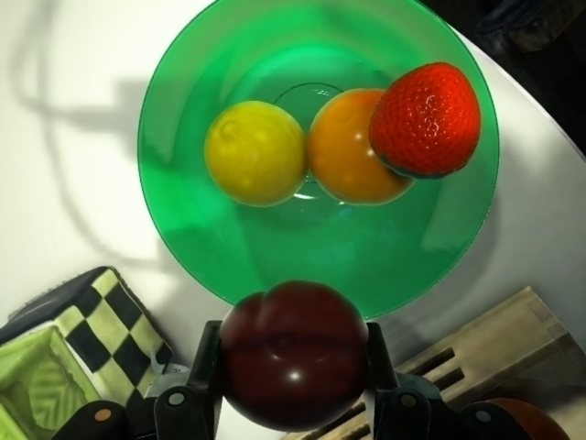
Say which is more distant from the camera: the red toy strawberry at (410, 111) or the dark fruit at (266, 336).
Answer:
red toy strawberry
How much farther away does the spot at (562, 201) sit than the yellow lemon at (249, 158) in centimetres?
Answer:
6.6
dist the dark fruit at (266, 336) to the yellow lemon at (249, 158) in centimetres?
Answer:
10.0
